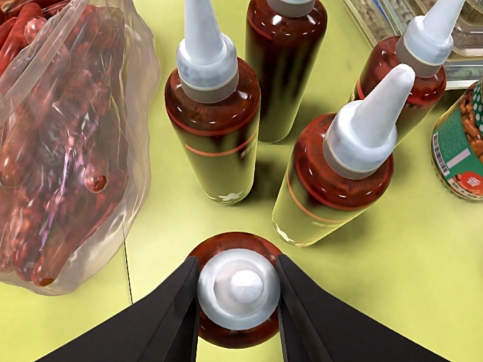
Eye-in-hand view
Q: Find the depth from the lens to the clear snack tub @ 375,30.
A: Depth: 323 mm.
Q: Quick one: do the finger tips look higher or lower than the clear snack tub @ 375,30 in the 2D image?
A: In the 2D image, the finger tips appear lower than the clear snack tub @ 375,30.
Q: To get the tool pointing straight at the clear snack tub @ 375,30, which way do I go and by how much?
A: Jog 153 mm to the right and 89 mm up.
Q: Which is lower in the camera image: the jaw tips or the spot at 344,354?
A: In the camera image, the spot at 344,354 appears lower than the jaw tips.
